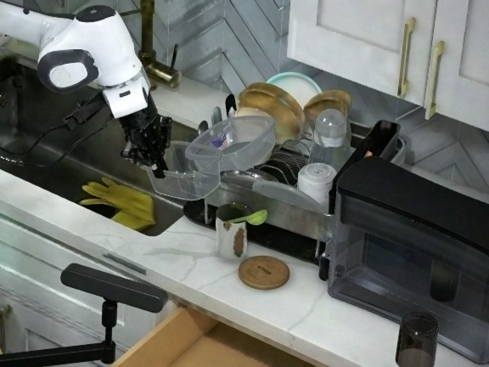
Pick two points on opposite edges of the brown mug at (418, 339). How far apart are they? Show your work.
Physical size ≈ 6.9 cm
Edge pixels: (398, 337), (437, 342)
Size in pixels = sqrt((437 - 398)^2 + (342 - 337)^2) = 39 px
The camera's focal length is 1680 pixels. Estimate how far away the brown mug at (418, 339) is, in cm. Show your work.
Depth = focal length * physical size / size in pixels = 1680 * 6.9 / 39 = 297.2 cm
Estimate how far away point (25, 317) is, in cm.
357.6
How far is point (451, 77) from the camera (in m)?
2.995
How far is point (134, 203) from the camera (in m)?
3.825
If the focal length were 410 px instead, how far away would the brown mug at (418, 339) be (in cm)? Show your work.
Depth = focal length * physical size / size in pixels = 410 * 6.9 / 39 = 72.5 cm
